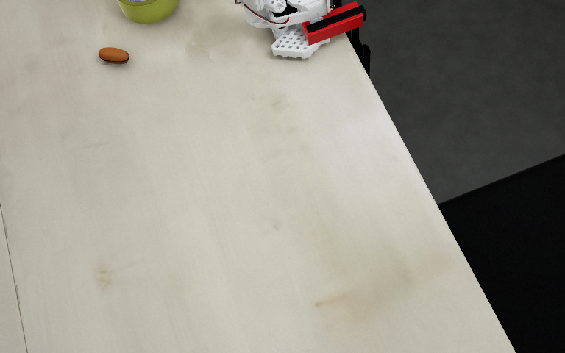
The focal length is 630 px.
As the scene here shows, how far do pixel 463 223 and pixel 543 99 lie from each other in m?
0.791

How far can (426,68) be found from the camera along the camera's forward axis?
179.0 centimetres

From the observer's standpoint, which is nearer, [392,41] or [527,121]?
[527,121]

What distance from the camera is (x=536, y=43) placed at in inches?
70.29

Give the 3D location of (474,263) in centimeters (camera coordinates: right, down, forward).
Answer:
(32.2, 14.6, 105.7)

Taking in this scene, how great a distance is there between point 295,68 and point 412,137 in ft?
2.711

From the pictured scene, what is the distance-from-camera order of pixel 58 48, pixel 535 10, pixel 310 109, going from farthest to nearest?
pixel 535 10 > pixel 58 48 > pixel 310 109

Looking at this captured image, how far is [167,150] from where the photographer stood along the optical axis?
912mm

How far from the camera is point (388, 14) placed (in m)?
1.884

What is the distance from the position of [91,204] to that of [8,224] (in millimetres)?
121

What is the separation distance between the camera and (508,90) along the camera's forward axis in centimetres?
173.2

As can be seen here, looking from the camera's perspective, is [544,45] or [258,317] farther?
[544,45]

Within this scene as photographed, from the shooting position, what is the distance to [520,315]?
101.4 centimetres

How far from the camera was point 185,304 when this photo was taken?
813 millimetres

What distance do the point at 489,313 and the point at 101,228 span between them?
0.522 m

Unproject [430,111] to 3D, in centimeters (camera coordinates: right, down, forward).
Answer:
(40.6, -17.9, 173.1)

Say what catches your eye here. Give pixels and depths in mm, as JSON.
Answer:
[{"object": "brown oval toy", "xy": [119, 56], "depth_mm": 966}]

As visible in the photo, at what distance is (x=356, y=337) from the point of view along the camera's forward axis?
77.2 cm
